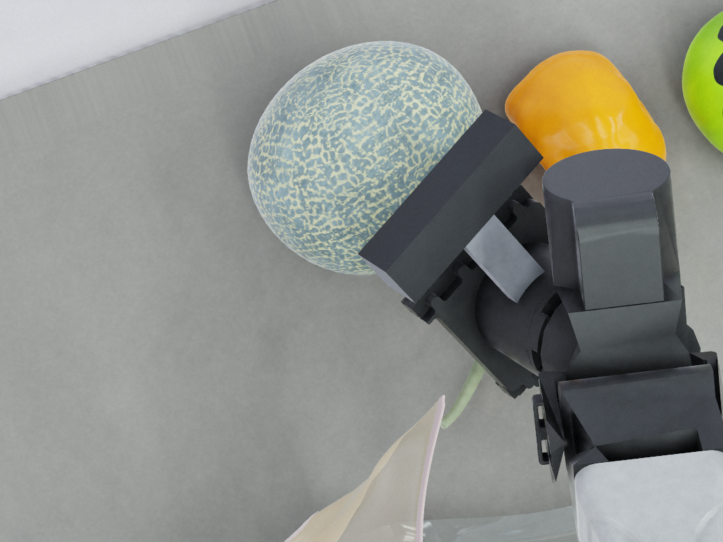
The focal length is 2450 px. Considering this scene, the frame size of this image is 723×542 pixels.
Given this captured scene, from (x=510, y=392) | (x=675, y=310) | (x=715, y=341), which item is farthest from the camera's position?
(x=715, y=341)

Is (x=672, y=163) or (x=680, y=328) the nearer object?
(x=680, y=328)

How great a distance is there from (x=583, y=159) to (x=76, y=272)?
35.1cm

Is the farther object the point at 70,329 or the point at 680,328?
the point at 70,329

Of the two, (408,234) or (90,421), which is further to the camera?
(90,421)

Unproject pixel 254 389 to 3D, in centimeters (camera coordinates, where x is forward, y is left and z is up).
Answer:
(132.4, 5.8, -6.4)

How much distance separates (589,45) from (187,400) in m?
0.294

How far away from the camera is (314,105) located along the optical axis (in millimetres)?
1217

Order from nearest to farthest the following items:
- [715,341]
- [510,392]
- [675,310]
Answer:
[675,310], [510,392], [715,341]

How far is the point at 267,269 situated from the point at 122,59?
0.145 meters

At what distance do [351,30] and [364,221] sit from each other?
0.185 meters

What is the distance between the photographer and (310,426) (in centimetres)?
131.8

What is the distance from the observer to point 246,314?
1.332 m

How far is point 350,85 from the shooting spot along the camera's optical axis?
47.86 inches

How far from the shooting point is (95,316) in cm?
133.6

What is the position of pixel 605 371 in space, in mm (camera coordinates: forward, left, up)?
(1084, -108, -44)

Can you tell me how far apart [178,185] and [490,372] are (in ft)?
0.785

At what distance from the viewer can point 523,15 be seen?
4.448 ft

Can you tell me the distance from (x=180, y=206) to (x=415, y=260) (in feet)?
0.871

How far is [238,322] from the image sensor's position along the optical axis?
4.368ft

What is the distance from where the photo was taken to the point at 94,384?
52.32 inches

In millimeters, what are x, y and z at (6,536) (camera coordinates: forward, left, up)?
(1316, 190, -142)

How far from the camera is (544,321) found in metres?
1.134
